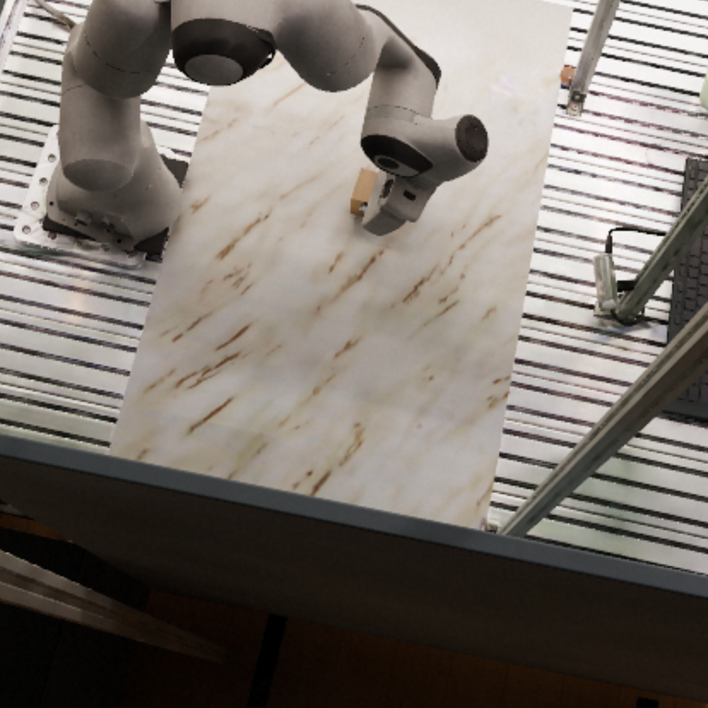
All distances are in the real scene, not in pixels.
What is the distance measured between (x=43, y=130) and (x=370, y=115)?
66.3 cm

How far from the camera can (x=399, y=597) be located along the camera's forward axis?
5.010 ft

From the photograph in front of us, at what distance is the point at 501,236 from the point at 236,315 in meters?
0.467

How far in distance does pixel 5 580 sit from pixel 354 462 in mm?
1044

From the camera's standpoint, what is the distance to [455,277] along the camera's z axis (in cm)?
192.9

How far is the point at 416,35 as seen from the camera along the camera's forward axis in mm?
2059

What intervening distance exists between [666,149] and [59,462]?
1.370 meters

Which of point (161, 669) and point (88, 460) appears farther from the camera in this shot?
point (161, 669)

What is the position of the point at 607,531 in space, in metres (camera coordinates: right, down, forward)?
(0.401, 0.279, 1.826)

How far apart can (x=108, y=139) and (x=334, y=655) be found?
4.426 ft

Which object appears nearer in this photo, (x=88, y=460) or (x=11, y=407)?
(x=88, y=460)

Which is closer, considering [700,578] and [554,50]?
[700,578]

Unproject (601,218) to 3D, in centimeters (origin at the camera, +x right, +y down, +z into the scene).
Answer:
(42.5, -23.4, 196.6)

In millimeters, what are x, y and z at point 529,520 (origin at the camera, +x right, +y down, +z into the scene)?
(213, 202, 1405)

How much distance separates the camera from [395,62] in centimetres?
162.6

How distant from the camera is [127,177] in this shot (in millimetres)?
1582

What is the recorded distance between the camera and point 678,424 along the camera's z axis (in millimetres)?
1863

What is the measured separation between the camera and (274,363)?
1.883 meters

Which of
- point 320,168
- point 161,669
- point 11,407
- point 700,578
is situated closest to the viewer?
point 700,578

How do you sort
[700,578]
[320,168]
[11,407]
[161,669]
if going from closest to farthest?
[700,578], [11,407], [320,168], [161,669]

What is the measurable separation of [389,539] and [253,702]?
5.033 ft

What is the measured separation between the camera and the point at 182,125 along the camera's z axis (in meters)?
2.002

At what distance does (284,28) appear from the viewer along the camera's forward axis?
1349mm
